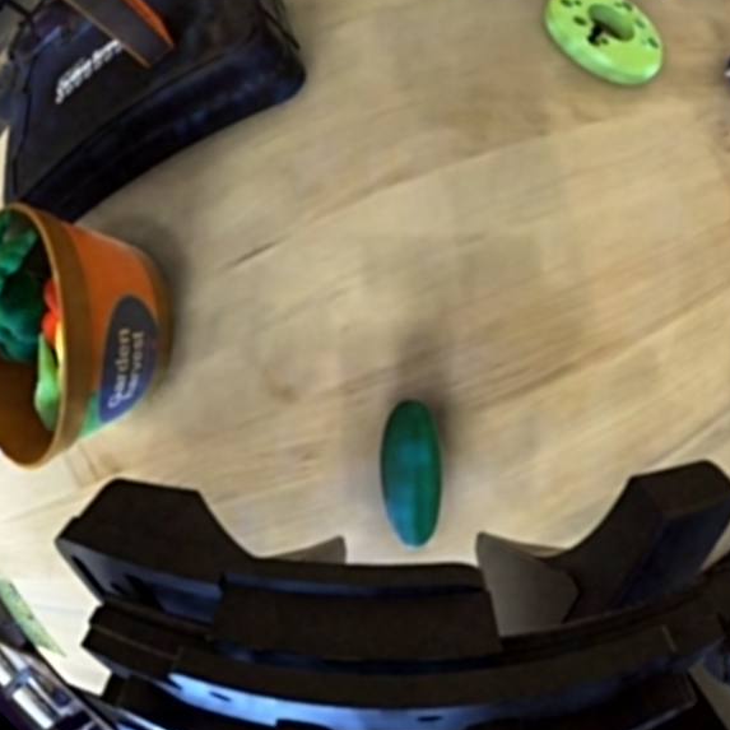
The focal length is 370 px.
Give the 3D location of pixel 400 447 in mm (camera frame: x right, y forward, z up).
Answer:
(17, 177, -40)

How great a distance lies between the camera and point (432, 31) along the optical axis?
16.7cm

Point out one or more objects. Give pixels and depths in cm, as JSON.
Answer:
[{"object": "lime green round disc", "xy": [636, 47], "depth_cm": 13.1}]

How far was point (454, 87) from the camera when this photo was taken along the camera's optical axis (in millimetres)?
173

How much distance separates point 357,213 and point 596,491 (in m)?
0.227

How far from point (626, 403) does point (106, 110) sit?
358mm

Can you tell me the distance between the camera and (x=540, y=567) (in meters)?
0.073

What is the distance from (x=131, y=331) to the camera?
169mm

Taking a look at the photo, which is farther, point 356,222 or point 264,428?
point 264,428

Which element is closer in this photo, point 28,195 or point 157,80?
point 157,80

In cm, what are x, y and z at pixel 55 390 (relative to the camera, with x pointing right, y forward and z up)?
(-15.8, 14.3, -1.5)

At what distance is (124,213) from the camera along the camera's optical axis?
0.210 metres

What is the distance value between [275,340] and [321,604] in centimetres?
18.5

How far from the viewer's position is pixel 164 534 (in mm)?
41

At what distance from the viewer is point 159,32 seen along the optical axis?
0.377 feet

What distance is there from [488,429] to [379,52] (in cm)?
24.3

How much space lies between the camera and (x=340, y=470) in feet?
0.704

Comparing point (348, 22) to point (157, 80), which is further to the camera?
point (348, 22)
